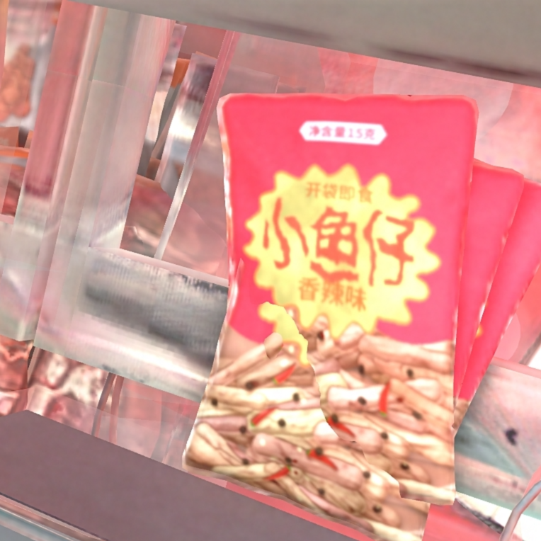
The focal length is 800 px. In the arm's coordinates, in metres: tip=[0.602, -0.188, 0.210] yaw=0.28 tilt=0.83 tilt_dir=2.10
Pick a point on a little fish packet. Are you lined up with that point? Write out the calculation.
Little fish packet: at (388, 207)
Going straight down, the gripper lands at: (394, 443)
Error right in the picture ≈ 0.002 m
Error up in the picture ≈ 0.066 m
Picture right, in the arm's axes = (cos(yaw), sin(yaw)) = (cos(0.28), sin(0.28)) = (0.961, 0.276)
Picture up, in the arm's axes = (-sin(yaw), cos(yaw)) = (-0.276, 0.961)
Move = error right × picture right + error up × picture up = 0.002 × (0.961, 0.276) + 0.066 × (-0.276, 0.961) = (-0.016, 0.064) m
Target = tip + move = (0.602, -0.188) + (-0.016, 0.064) = (0.586, -0.124) m
Distance to move = √((-0.016)² + 0.064²) = 0.066 m
Lined up (within 0.02 m)? 0.066 ≥ 0.02, so no
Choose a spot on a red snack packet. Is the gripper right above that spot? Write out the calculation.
Red snack packet: at (279, 456)
Going straight down, the gripper lands at: (394, 443)
Error right in the picture ≈ -0.037 m
Error up in the picture ≈ -0.004 m
Picture right, in the arm's axes = (cos(yaw), sin(yaw)) = (cos(0.28), sin(0.28)) = (0.961, 0.276)
Picture up, in the arm's axes = (-sin(yaw), cos(yaw)) = (-0.276, 0.961)
Move = error right × picture right + error up × picture up = -0.037 × (0.961, 0.276) + (-0.004) × (-0.276, 0.961) = (-0.034, -0.014) m
Target = tip + move = (0.602, -0.188) + (-0.034, -0.014) = (0.568, -0.202) m
Distance to move = √((-0.034)² + (-0.014)²) = 0.037 m
Lined up (within 0.02 m)? 0.037 ≥ 0.02, so no
